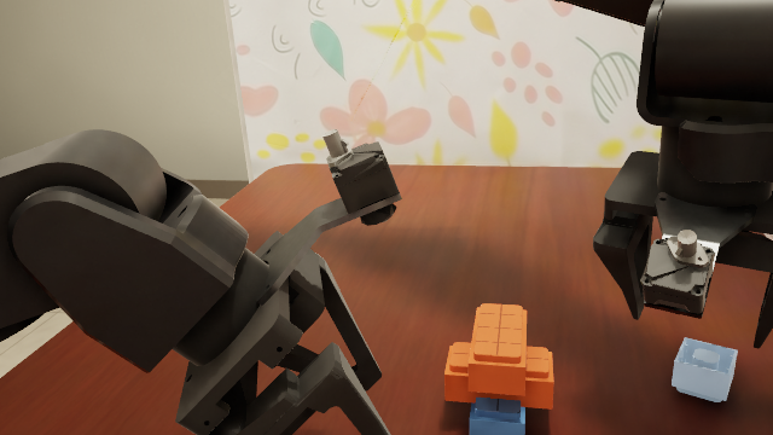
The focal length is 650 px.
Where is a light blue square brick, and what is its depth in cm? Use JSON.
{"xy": [693, 367], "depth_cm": 40.5}
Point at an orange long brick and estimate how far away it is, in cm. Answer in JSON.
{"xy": [490, 336], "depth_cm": 38.0}
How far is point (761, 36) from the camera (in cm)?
28.6
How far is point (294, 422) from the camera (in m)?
0.277
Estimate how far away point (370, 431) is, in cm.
29.2
